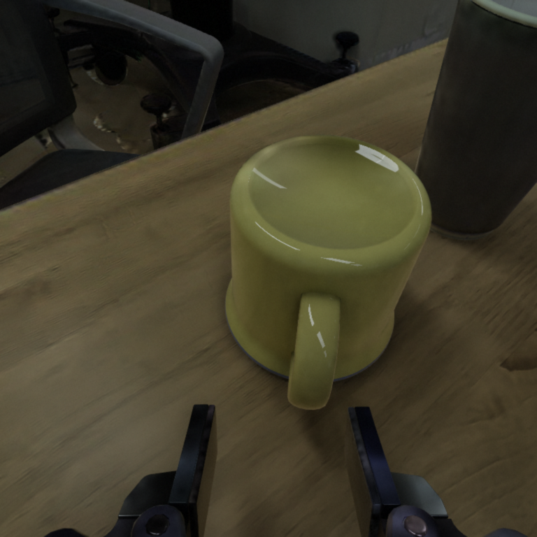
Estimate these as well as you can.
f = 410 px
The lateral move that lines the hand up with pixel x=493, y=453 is 4 inches to the right.
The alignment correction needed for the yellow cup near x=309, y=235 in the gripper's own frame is 0 inches to the right and 2 inches up.
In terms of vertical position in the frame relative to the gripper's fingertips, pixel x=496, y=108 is further up.
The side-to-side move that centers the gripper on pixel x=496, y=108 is 4 inches to the right.
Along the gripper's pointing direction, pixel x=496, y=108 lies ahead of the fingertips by 4 inches.
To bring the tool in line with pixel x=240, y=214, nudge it left.
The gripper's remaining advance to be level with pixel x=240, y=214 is 2 inches.
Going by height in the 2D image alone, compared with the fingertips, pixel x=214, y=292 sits higher.
